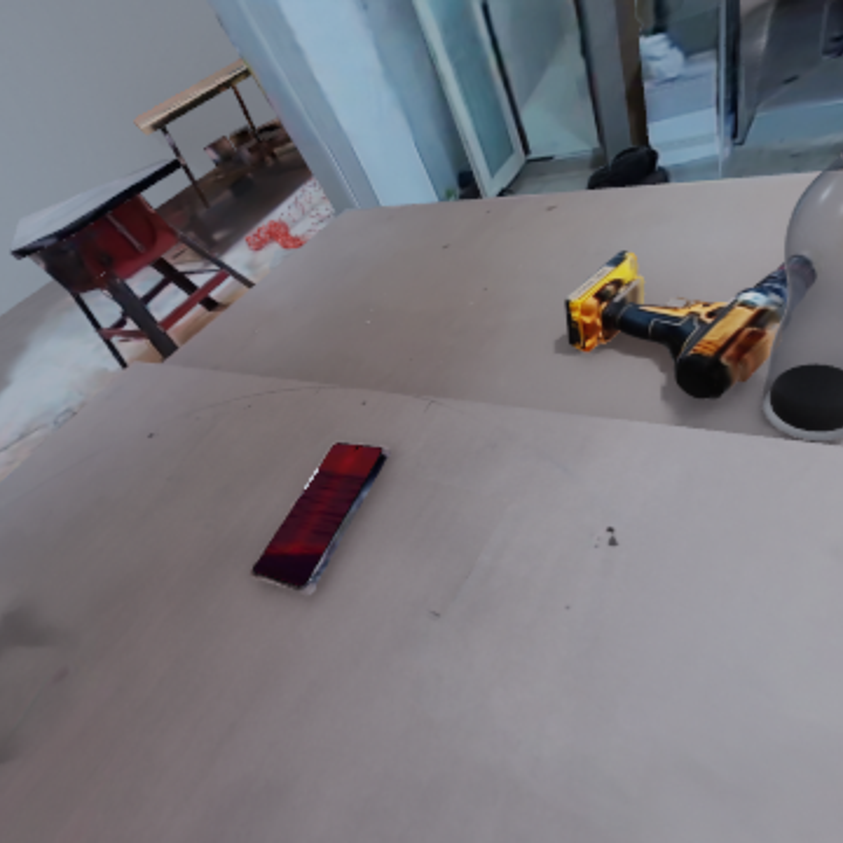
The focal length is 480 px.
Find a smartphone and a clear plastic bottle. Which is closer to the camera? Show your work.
Smartphone: pixel (324, 516), depth ≈ 49.5 cm
Clear plastic bottle: pixel (823, 357), depth ≈ 35.3 cm
Depths: 35.3 < 49.5
Closer: clear plastic bottle
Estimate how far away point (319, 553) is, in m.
0.465
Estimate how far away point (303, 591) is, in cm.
44.4
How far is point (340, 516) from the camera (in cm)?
48.8
